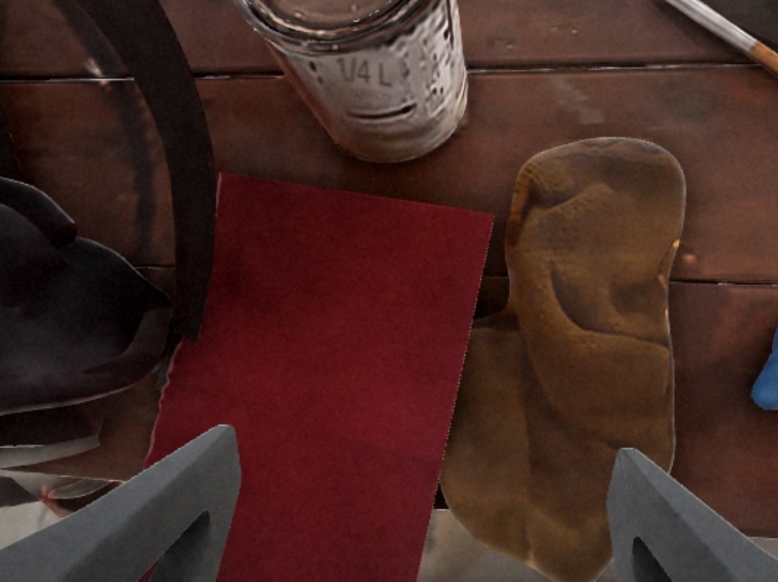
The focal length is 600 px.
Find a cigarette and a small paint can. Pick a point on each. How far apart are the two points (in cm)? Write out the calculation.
Cigarette: pixel (765, 53), depth ≈ 28.4 cm
Small paint can: pixel (384, 114), depth ≈ 25.4 cm
Gap in the image plane ≈ 18.2 cm
Depth gap = 28.4 - 25.4 = 3.0 cm
Total distance = √(gap in the image plane² + depth gap²) = √(18.2² + 3.0²) = 18.4 cm
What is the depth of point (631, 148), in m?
0.277
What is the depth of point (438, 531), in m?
0.999
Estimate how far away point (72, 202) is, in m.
0.331
